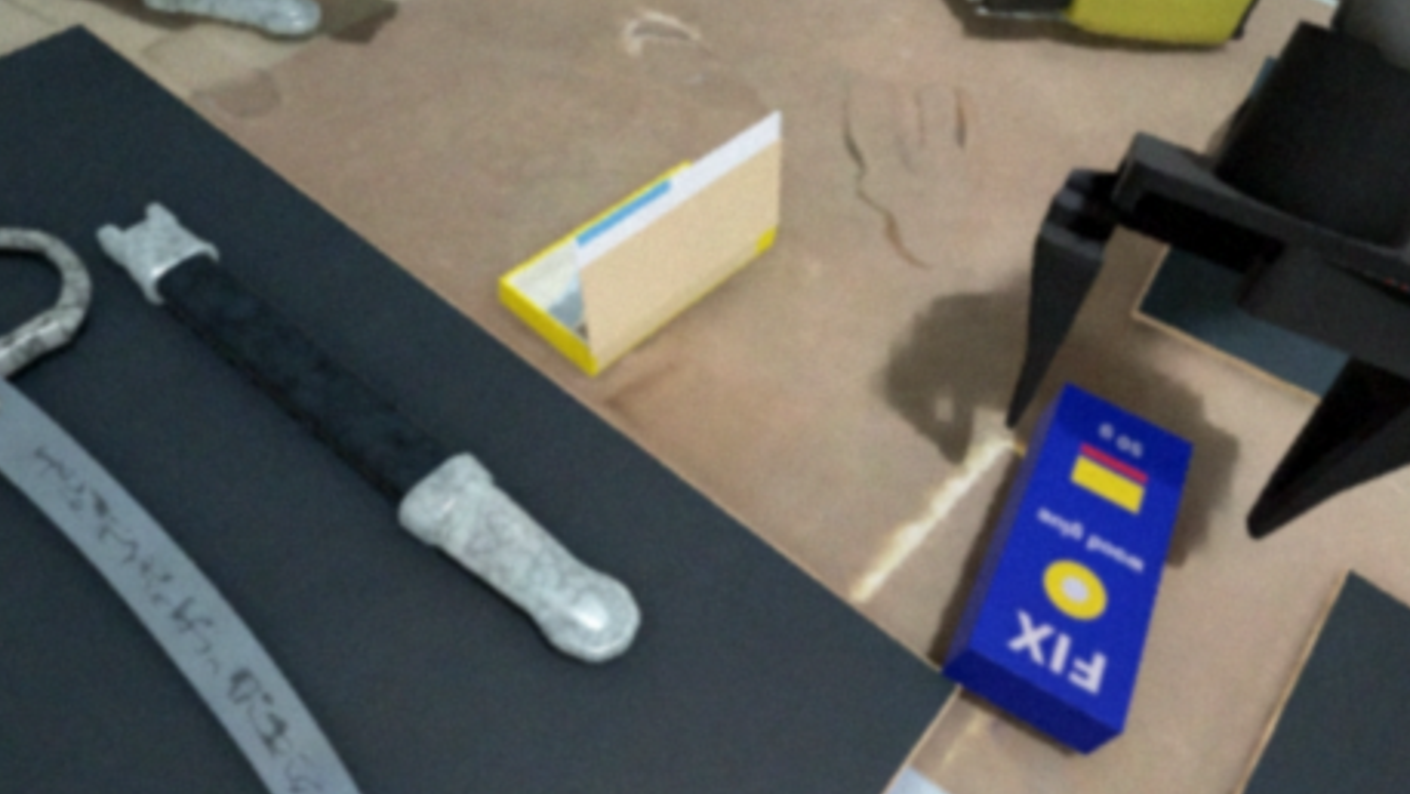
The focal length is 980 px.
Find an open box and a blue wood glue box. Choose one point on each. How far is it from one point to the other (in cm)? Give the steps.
Open box: at (663, 226), depth ≈ 38.1 cm
Blue wood glue box: at (1066, 503), depth ≈ 34.9 cm
Offset across the image ≈ 17.7 cm
Depth offset = 38.1 − 34.9 = 3.2 cm
Total distance = √(offset across the image² + depth offset²) = √(17.7² + 3.2²) = 18.0 cm
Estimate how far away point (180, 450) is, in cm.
35.6
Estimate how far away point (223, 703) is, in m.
0.297
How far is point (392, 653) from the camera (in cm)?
31.7
